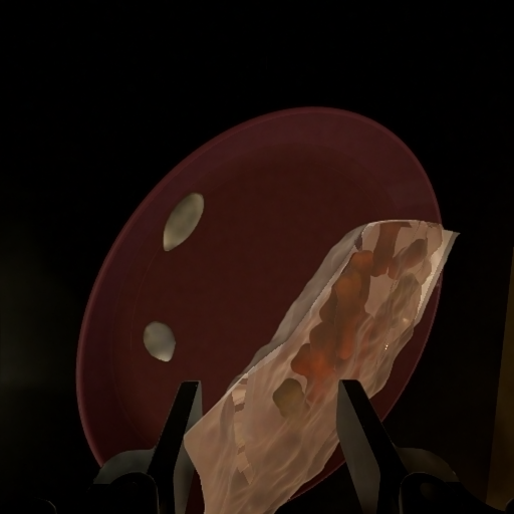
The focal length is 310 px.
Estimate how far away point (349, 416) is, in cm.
9.7
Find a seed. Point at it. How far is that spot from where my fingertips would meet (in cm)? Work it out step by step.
Where the fingertips would meet: pixel (269, 399), depth ~ 11.4 cm
Seed: pixel (193, 203), depth ~ 11.3 cm
Ahead = object depth - fingertip depth = 11.3 - 11.4 = -0.1 cm
Right of the fingertips ~ -2.8 cm
Down from the fingertips ~ -7.1 cm
Straight-line distance = sqrt(ahead**2 + right**2 + down**2) = sqrt((-0.1)**2 + (-2.8)**2 + (-7.1)**2) = 7.6 cm
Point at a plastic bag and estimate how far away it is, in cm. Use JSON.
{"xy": [317, 332], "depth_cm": 11.2}
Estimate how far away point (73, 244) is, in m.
0.103
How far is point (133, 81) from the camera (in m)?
0.100
